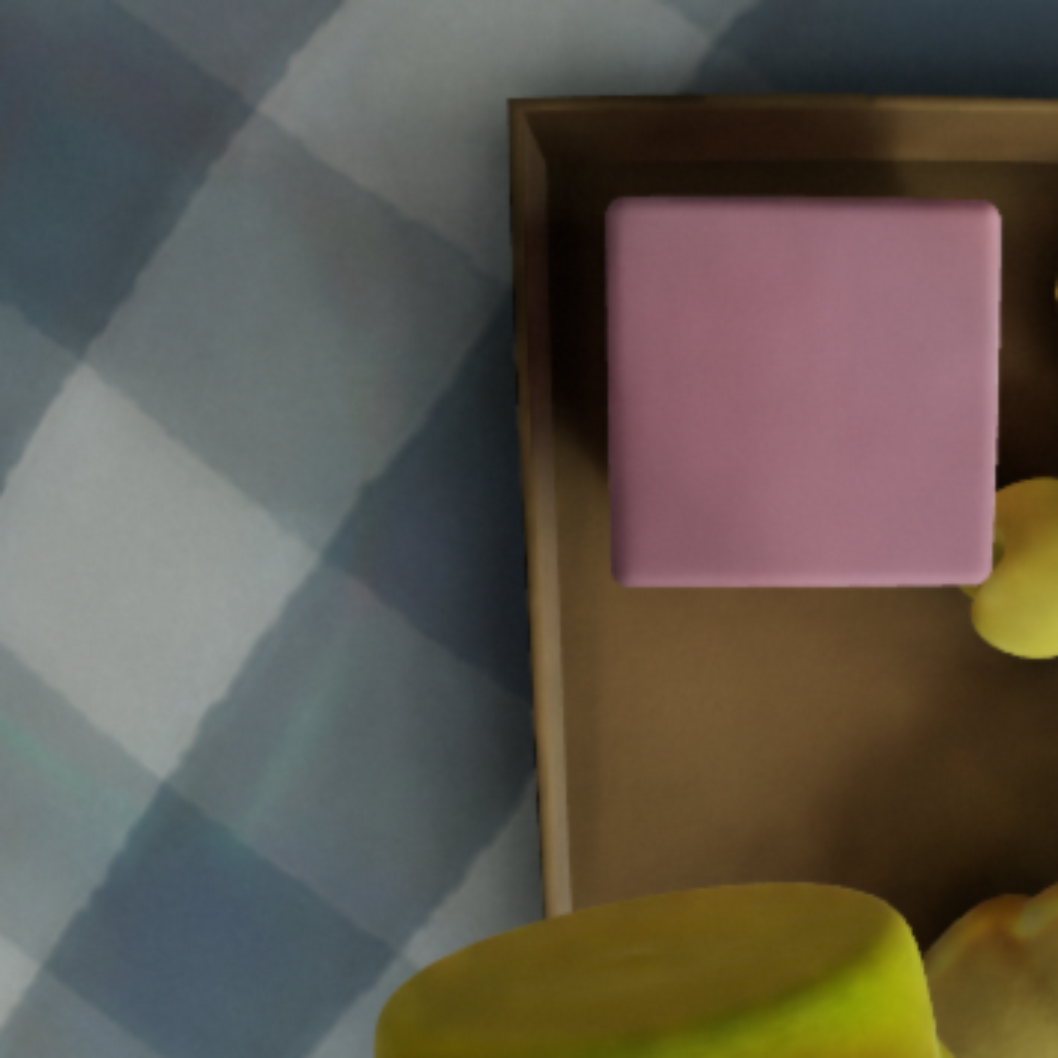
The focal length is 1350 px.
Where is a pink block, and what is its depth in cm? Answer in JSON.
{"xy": [880, 362], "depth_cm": 16.3}
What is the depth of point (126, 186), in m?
0.210
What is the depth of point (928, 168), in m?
0.205
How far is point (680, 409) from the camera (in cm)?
16.5
